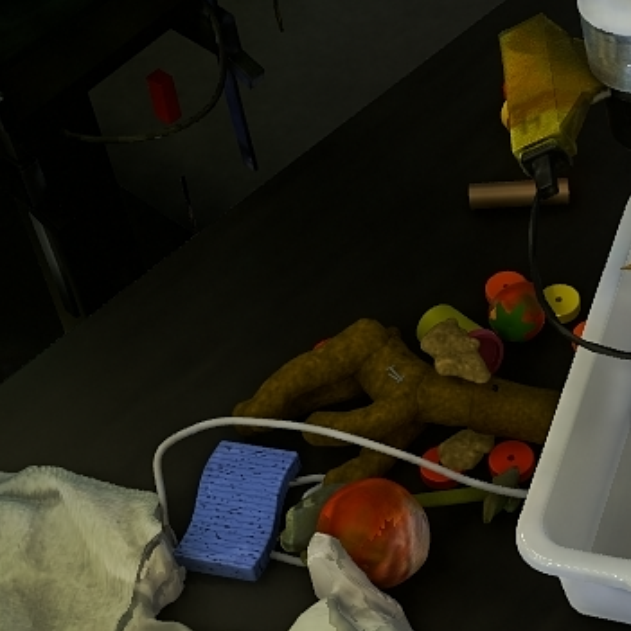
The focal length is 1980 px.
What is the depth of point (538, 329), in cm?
153.5
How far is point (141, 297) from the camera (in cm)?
161.4
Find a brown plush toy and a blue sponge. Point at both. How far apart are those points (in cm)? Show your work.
Brown plush toy: at (408, 401), depth ≈ 146.0 cm
Blue sponge: at (245, 482), depth ≈ 145.5 cm
Gap across the image ≈ 13.3 cm
Depth gap = 146.0 - 145.5 = 0.5 cm
Total distance = sqrt(gap across the image^2 + depth gap^2) = sqrt(13.3^2 + 0.5^2) = 13.3 cm
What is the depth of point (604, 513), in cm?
143.1
